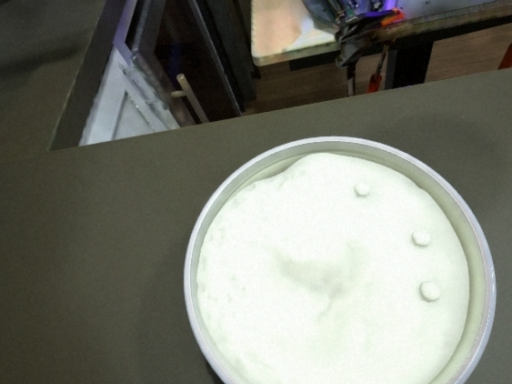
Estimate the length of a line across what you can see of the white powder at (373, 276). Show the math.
Actual size ≈ 15.1 cm
Endpoints: (197, 276), (469, 276)
Size in pixels = 469 - 197 = 272 px
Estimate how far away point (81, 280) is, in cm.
30.0
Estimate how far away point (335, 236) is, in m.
0.212
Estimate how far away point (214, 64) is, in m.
1.228
